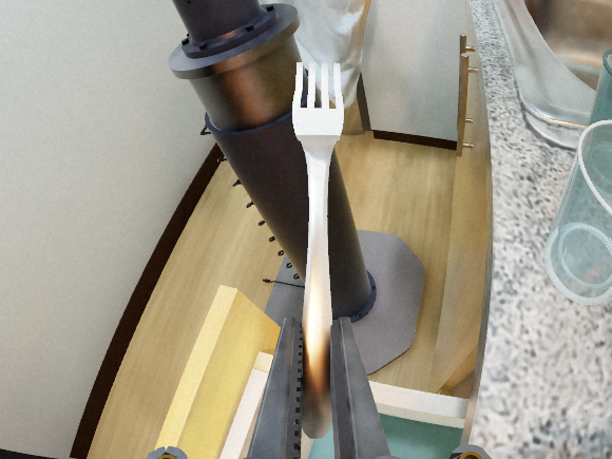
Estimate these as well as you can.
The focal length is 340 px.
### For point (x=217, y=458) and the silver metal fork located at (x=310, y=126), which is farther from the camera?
point (x=217, y=458)

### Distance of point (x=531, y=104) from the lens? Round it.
24 cm

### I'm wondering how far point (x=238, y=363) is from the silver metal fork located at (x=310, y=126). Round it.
22 cm

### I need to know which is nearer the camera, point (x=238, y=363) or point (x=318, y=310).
point (x=318, y=310)

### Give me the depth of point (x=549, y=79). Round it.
25 cm

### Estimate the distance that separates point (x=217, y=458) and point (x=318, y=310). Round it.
24 cm

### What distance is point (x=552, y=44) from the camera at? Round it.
48 cm

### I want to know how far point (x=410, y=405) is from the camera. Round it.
25 cm

